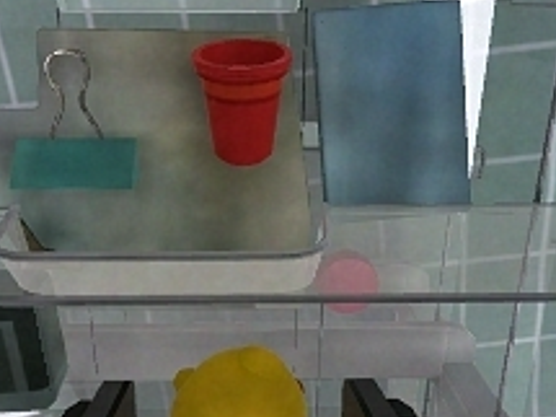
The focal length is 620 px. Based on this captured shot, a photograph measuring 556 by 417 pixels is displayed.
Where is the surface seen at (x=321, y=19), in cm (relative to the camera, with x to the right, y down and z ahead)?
(1.2, -5.5, 18.7)

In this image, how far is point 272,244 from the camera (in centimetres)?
21.5

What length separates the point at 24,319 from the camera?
13.3cm

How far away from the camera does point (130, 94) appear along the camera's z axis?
0.196 m

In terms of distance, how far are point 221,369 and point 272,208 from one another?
0.251 feet

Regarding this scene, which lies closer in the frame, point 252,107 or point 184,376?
point 184,376

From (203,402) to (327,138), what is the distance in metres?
0.094

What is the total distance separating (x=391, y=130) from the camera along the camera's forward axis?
7.81 inches

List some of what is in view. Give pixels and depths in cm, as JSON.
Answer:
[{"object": "small red tapered cylinder", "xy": [257, 89], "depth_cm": 17.5}, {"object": "round yellow toy", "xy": [241, 394], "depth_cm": 14.0}, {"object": "blue slab", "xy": [378, 76], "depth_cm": 19.3}, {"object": "teal binder clip", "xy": [99, 154], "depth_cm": 19.4}]

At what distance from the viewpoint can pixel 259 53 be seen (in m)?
0.192

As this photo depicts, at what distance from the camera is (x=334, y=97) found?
7.64 inches

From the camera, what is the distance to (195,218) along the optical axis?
210 millimetres

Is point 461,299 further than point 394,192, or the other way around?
point 394,192

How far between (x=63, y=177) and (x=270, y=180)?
6.6cm

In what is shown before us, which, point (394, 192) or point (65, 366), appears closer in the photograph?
point (65, 366)

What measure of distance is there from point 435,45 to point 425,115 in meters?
0.020

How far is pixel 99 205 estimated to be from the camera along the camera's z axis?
20.6 cm

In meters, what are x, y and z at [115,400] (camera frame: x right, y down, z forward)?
(-0.036, 0.042, 0.130)
